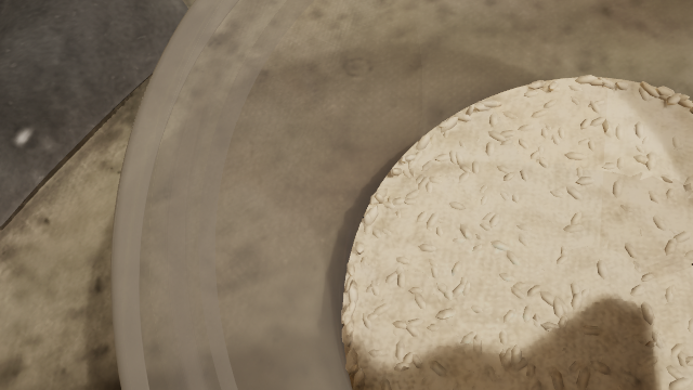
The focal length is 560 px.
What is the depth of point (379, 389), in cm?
11.5
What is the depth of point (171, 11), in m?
0.188
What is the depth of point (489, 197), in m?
0.128
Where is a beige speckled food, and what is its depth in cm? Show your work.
Location: (558, 118)
Edge pixels: (501, 120), (607, 123)
Size in pixels = √((607 − 501)² + (123 − 120)²) = 106 px
True size ≈ 2.4 cm
Distance from the camera = focal length × true size ÷ size in pixels = 560 × 2.4 ÷ 106 = 12.7 cm
